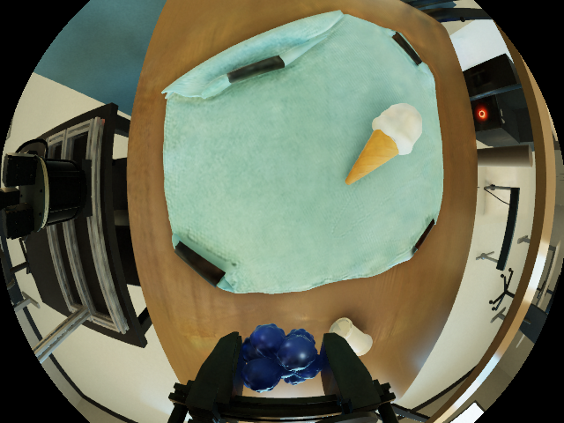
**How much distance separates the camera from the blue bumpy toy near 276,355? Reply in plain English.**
Measured from the camera, the blue bumpy toy near 276,355 is 8.1cm away.

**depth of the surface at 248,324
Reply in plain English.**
The distance between the camera and the surface at 248,324 comes out to 17.9cm.

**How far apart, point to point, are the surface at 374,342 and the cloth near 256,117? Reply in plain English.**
The distance from the surface at 374,342 to the cloth near 256,117 is 29.7cm.

